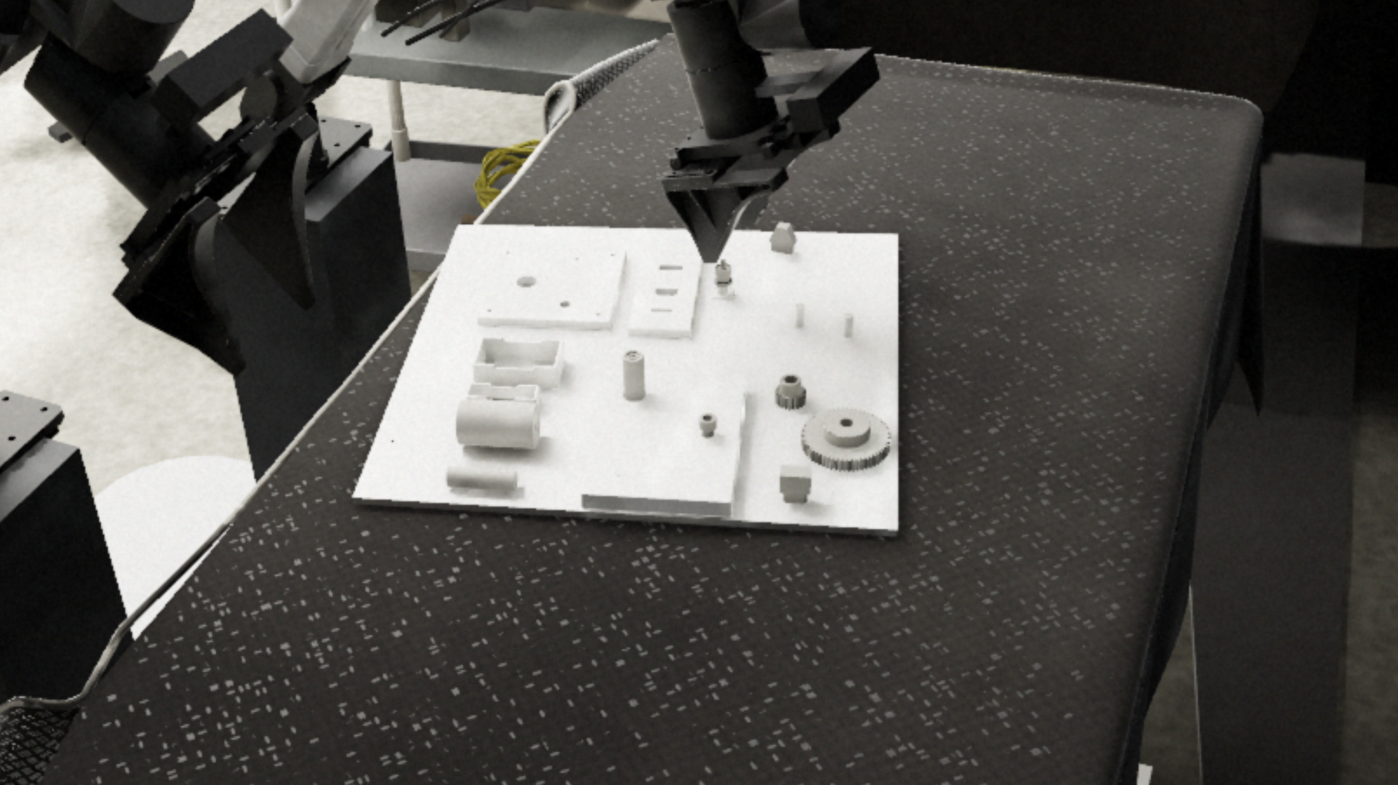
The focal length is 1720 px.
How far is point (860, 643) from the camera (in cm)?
109.4
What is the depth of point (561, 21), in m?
2.686
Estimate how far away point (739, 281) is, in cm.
143.0
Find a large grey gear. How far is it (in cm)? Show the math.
Position in the image: (826, 439)
Edges: (800, 439), (890, 439)
Size in the image = 890 − 800 = 90 px
Actual size ≈ 6.3 cm
Depth = focal length × actual size / size in the image = 1720 × 6.3 / 90 = 120.4 cm
